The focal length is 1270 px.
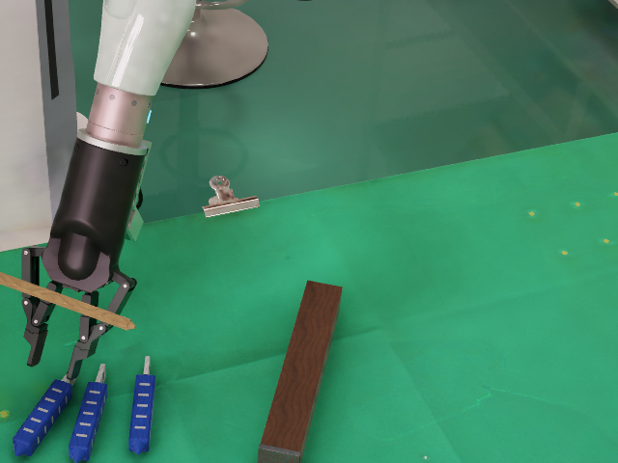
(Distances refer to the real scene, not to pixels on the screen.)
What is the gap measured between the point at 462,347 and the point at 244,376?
0.26 metres

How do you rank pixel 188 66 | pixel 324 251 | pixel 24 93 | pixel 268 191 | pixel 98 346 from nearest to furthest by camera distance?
1. pixel 98 346
2. pixel 324 251
3. pixel 24 93
4. pixel 268 191
5. pixel 188 66

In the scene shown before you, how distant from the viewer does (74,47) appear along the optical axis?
3.08m

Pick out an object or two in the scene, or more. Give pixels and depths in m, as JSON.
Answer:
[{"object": "sleeve", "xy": [295, 394], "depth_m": 1.347}, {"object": "blue block", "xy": [33, 437], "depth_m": 1.304}, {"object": "bar", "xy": [76, 306], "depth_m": 1.164}]

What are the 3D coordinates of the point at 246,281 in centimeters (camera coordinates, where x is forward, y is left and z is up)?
(153.3, 7.5, -6.0)

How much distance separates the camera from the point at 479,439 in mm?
1377

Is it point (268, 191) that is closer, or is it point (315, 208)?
point (315, 208)

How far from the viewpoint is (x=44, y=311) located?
4.233 ft

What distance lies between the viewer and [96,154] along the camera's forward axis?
1234 millimetres

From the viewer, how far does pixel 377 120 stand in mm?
2956

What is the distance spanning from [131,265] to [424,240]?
1.217 ft

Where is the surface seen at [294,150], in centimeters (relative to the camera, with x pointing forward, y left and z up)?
(284.3, 3.1, 18.0)

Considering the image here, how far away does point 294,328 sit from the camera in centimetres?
142.1

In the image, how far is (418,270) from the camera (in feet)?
5.16

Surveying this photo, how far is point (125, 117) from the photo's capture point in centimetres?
123.6

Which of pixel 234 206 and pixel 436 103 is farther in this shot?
pixel 436 103

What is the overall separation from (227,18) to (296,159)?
54.9cm

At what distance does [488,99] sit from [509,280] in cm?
154.0
